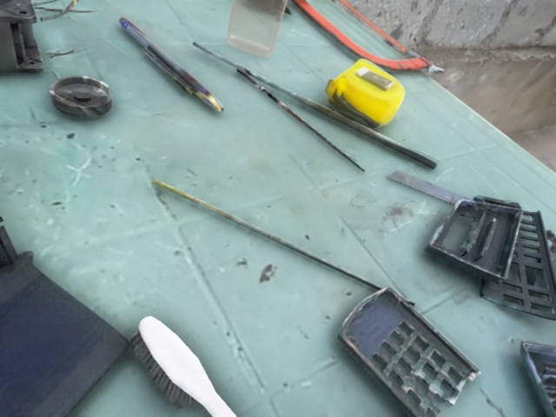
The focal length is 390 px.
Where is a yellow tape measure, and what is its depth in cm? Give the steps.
Position in the image: (376, 105)
Endpoints: (337, 77), (396, 111)
Size in pixels = sqrt((396 - 337)**2 + (111 - 77)**2) = 68 px
Physical size ~ 5.9 cm
Distance = focal length * physical size / size in pixels = 390 * 5.9 / 68 = 33.8 cm
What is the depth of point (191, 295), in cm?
18.9
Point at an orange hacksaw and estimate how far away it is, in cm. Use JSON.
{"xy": [339, 38], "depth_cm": 45.9}
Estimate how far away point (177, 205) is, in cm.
22.5
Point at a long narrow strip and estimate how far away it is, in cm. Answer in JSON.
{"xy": [166, 59], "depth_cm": 31.7}
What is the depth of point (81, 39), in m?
0.32
